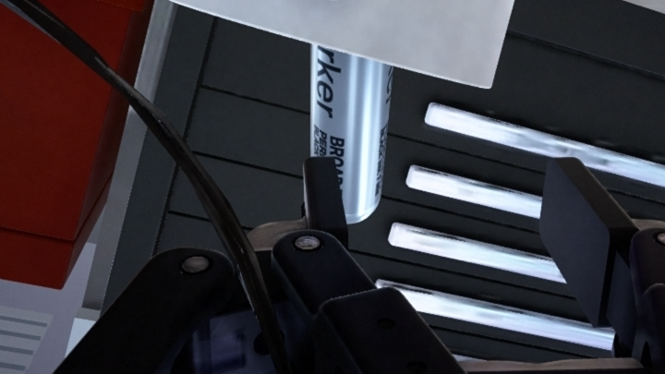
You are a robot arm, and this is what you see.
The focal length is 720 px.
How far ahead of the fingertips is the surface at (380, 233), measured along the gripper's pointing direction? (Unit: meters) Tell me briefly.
About 0.373 m along the axis.
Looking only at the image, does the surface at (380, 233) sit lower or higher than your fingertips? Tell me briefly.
In the image, the surface at (380, 233) appears lower than the fingertips.
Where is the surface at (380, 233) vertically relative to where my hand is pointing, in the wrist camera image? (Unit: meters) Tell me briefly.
That's 0.228 m down, gripper frame.
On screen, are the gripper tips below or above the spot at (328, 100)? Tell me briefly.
The gripper tips appear below the spot at (328, 100) in the image.
